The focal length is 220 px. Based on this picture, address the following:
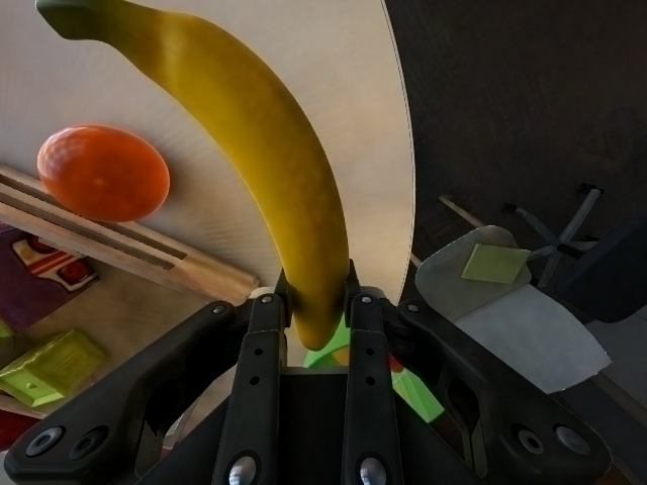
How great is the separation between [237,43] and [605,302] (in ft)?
5.527

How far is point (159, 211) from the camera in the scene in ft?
0.715

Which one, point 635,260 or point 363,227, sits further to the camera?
point 635,260

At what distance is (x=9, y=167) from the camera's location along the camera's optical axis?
0.199 meters

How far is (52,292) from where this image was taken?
19.9cm

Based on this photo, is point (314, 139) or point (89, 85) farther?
point (89, 85)

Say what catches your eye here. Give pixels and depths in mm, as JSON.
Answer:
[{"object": "yellow banana", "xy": [226, 99], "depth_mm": 75}, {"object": "white chair", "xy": [546, 334], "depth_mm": 875}, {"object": "swivel chair", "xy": [605, 268], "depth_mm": 948}, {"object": "green rectangular slab", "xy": [487, 259], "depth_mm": 957}, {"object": "lime green block", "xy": [41, 370], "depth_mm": 237}, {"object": "orange", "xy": [118, 183], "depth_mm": 145}]

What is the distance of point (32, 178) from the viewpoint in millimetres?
201

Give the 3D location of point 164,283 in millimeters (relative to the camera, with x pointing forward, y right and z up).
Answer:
(188, -136, -35)

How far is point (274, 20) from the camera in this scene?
0.160 metres

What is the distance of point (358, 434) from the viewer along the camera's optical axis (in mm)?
48

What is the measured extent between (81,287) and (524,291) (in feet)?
4.698

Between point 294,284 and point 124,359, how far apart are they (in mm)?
344

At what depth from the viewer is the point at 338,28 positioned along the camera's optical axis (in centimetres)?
16.2

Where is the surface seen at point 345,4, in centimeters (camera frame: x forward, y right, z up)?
(15.7, 1.5, 16.9)

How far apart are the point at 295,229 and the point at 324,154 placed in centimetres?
3.5

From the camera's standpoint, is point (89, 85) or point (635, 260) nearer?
point (89, 85)

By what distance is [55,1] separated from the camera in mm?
64
